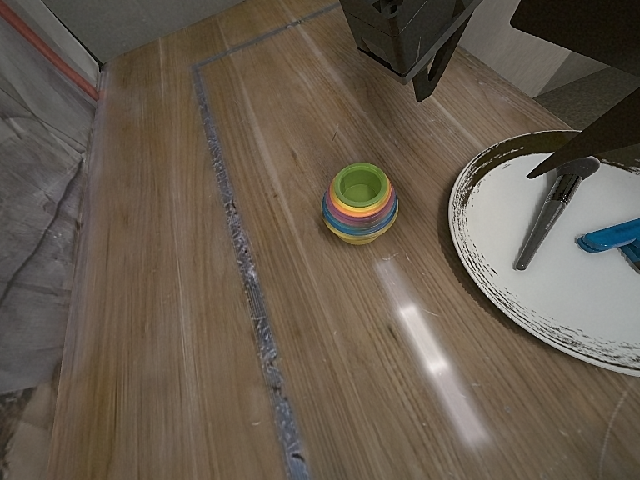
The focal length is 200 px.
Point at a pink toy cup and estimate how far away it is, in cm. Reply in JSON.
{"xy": [349, 222], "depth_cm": 20.0}
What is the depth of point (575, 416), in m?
0.173
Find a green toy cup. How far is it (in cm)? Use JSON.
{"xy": [357, 192], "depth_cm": 22.3}
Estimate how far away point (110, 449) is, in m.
0.220
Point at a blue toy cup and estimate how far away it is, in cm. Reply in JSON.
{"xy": [344, 230], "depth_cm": 21.1}
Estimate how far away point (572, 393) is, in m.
0.178
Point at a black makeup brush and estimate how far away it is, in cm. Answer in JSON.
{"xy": [553, 207], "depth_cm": 21.6}
